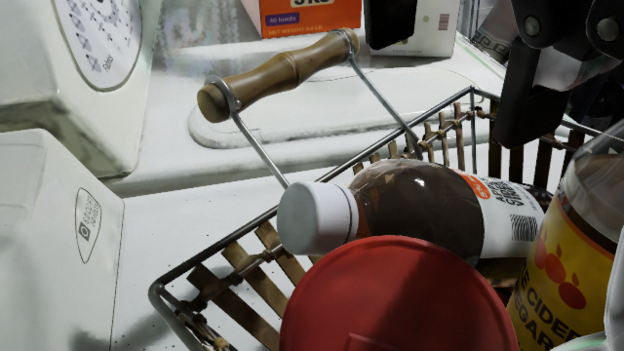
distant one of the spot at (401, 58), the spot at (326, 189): The spot at (401, 58).
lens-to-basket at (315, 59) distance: 10.0 inches.
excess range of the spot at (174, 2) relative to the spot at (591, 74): 26.5 inches.
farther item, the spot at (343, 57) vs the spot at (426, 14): The spot at (426, 14).
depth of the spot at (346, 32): 10.6 inches.
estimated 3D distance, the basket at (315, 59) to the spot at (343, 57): 0.9 inches.
